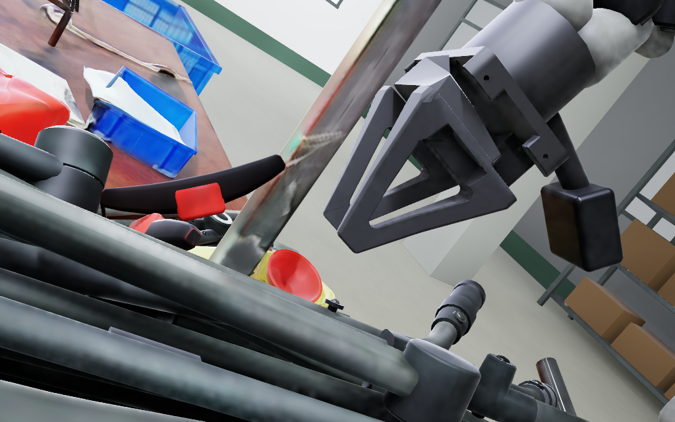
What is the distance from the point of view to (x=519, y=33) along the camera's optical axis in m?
0.314

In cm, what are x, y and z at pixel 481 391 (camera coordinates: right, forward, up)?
(8.0, 36.8, -10.0)

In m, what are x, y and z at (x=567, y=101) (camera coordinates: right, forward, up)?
(0.113, 0.329, 0.054)

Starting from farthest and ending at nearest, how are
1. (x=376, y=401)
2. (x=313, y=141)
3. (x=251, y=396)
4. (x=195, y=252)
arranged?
(x=195, y=252), (x=313, y=141), (x=376, y=401), (x=251, y=396)

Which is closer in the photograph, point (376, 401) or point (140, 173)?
point (376, 401)

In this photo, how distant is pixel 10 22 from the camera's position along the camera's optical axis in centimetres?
159.0

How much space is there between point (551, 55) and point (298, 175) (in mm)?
334

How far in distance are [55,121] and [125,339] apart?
885 mm

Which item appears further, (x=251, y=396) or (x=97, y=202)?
(x=97, y=202)

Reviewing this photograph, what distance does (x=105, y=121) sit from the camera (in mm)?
1321

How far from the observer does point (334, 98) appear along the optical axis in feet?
1.927

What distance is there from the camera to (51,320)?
0.822 ft

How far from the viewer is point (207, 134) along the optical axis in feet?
5.974

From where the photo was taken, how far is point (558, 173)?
351mm

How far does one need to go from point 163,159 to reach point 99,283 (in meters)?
1.050

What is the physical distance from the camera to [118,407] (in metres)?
0.193

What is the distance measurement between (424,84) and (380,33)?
286 millimetres
